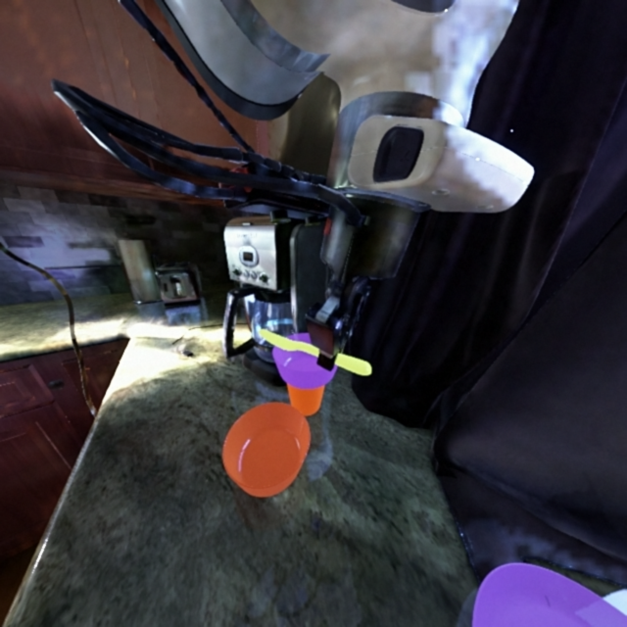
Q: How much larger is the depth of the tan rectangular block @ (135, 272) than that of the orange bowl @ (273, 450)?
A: ~55.6 cm
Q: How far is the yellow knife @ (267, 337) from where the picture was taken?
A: ~27.4 cm
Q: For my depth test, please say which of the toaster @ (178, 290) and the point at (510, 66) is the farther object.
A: The toaster @ (178, 290)
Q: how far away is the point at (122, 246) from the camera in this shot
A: ~80.3 cm
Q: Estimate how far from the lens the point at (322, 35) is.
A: ~8.4 cm
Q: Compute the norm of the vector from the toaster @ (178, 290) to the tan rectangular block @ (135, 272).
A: ~21.1 cm
